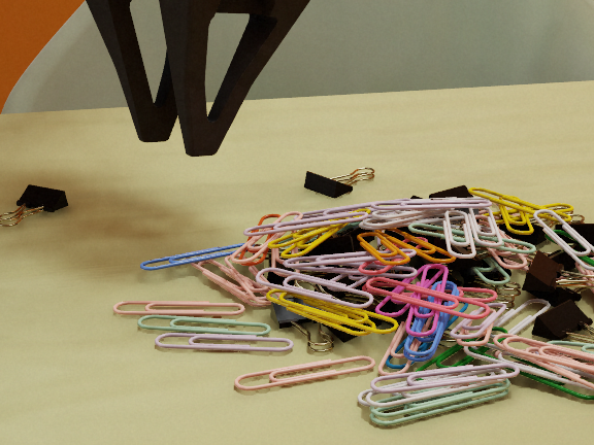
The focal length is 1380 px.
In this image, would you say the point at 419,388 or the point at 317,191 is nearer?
the point at 419,388

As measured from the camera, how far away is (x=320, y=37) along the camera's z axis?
152.9cm

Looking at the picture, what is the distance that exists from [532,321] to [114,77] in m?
0.965

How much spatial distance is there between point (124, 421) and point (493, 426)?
11.7cm

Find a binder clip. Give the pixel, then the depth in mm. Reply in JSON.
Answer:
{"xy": [52, 202], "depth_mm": 618}

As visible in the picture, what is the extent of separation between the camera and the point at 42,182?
65.5 centimetres

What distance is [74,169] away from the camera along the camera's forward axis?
26.45 inches

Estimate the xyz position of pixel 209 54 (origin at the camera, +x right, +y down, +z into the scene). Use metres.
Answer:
(-0.095, -0.185, 1.516)

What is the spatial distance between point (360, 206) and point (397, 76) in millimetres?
973

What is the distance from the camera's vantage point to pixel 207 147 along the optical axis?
0.561 m

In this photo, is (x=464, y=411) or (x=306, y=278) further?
(x=306, y=278)

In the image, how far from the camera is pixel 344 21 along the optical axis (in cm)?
152.8

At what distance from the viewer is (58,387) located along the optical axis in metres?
0.464

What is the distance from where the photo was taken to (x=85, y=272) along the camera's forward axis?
555 mm

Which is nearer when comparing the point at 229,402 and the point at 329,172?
the point at 229,402

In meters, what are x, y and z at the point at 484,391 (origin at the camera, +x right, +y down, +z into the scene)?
(0.060, 0.055, 0.448)

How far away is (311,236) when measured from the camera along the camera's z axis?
53.4cm

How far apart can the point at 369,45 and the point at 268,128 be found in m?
0.820
